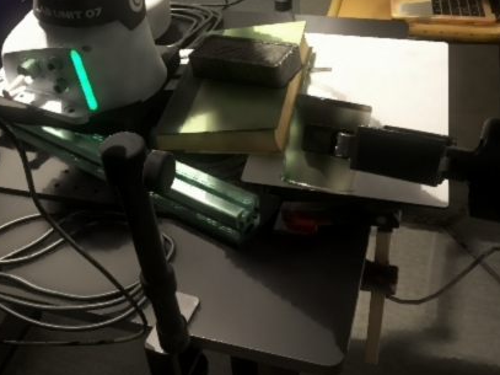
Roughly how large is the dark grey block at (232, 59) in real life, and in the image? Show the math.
True size ≈ 13.4 cm
Endpoints: (188, 55), (302, 67)
Size in pixels = sqrt((302 - 188)^2 + (67 - 55)^2) = 115 px
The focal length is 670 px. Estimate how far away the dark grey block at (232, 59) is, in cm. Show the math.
Depth = focal length * true size / size in pixels = 670 * 13.4 / 115 = 78.1 cm
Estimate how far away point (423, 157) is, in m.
0.441
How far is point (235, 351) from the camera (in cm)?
60.5
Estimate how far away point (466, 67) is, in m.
1.887
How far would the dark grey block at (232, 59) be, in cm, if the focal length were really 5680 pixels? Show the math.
Depth = focal length * true size / size in pixels = 5680 * 13.4 / 115 = 661.8 cm
